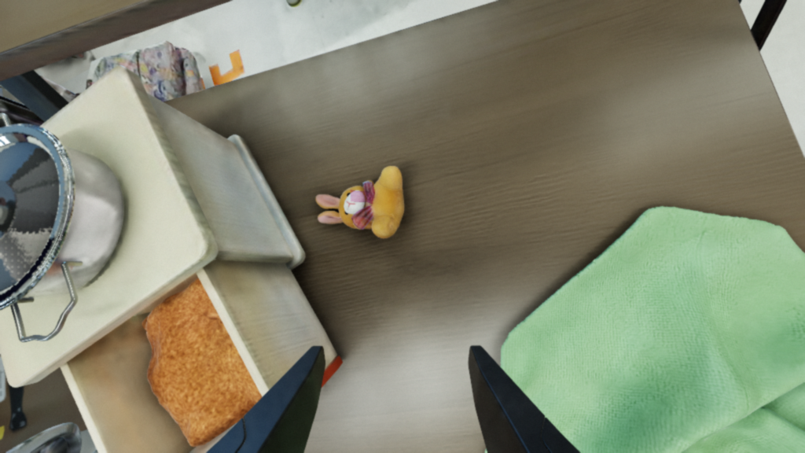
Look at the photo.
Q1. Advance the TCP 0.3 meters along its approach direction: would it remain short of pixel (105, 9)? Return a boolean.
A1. false

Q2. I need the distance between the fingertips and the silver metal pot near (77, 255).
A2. Estimated at 0.174 meters.

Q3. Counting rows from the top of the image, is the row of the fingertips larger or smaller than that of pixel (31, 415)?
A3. The row number is smaller for the fingertips.

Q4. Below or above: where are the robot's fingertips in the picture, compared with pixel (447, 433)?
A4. In the picture, the robot's fingertips are above pixel (447, 433).

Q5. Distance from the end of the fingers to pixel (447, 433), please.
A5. About 0.165 meters from pixel (447, 433).

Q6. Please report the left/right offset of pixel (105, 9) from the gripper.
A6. Looks like 0.176 meters to the left.

